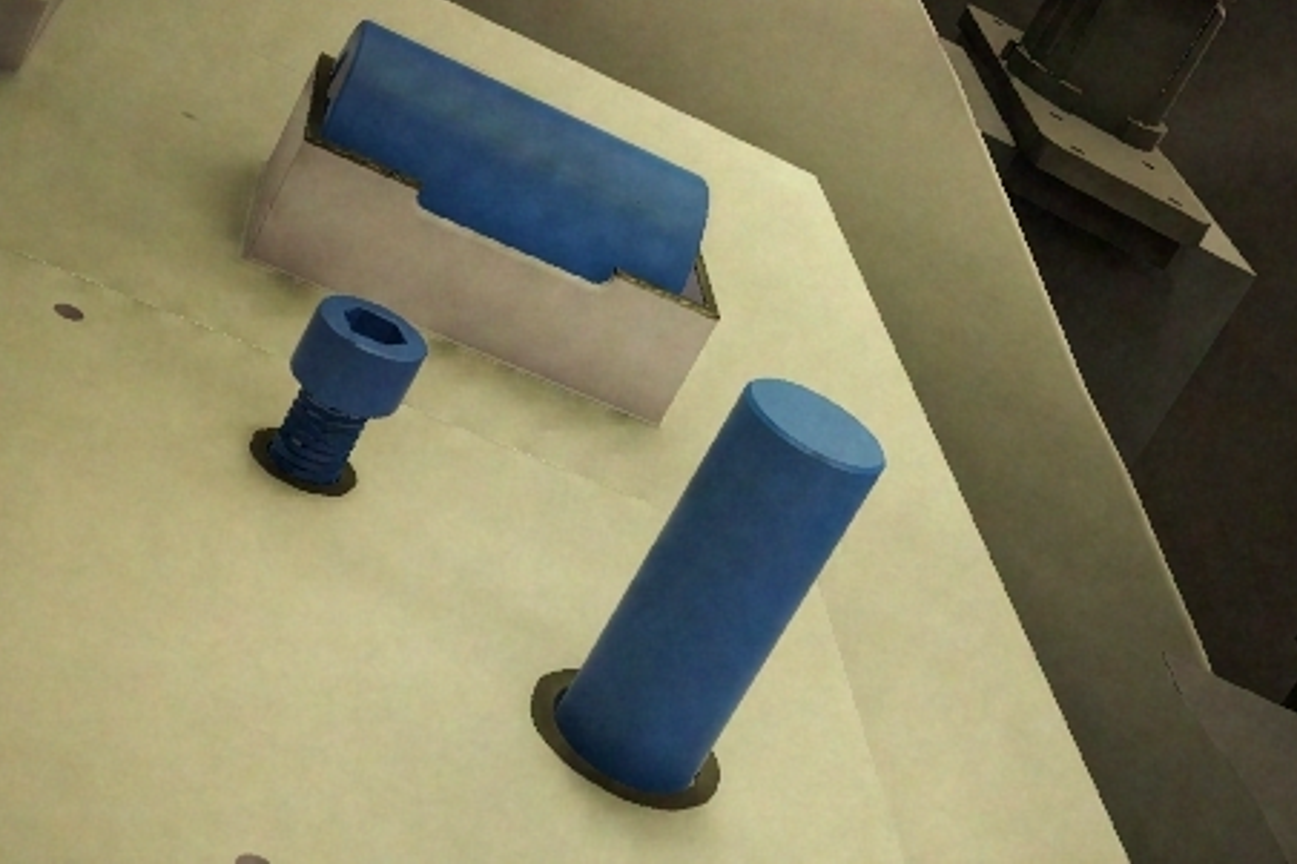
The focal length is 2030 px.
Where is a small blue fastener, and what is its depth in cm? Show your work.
Pixel: (354, 377)
Opposite edges: (297, 478), (382, 307)
Size in the image = √((382 − 297)² + (478 − 307)²) = 191 px
Real size ≈ 2.1 cm
Depth = focal length × real size ÷ size in the image = 2030 × 2.1 ÷ 191 = 22.3 cm
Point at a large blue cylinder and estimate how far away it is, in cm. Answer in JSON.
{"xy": [595, 188], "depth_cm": 30.1}
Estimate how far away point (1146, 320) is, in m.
0.736
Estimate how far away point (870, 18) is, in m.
0.777
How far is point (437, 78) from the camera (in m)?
0.295
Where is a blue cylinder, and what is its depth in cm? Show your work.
Pixel: (641, 687)
Opposite edges: (602, 772), (831, 399)
Size in the image = √((831 − 602)² + (772 − 399)²) = 438 px
Real size ≈ 4.4 cm
Depth = focal length × real size ÷ size in the image = 2030 × 4.4 ÷ 438 = 20.4 cm
